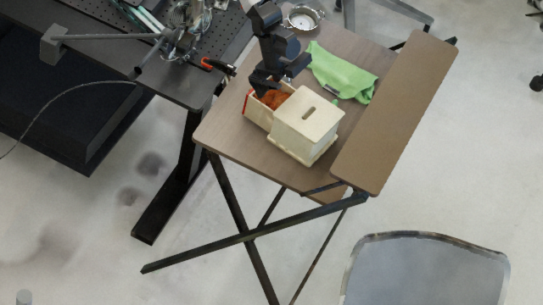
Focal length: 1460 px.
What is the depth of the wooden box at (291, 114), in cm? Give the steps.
Actual size ≈ 18.4 cm
Edge pixels: (273, 143), (309, 88)
Size in the image = √((309 − 273)² + (143 − 88)²) = 66 px
Distance = focal length × actual size ÷ size in the image = 1460 × 18.4 ÷ 66 = 407.0 cm
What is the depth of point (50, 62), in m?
4.171
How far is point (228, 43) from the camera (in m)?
4.242
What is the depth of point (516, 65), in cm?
538.4
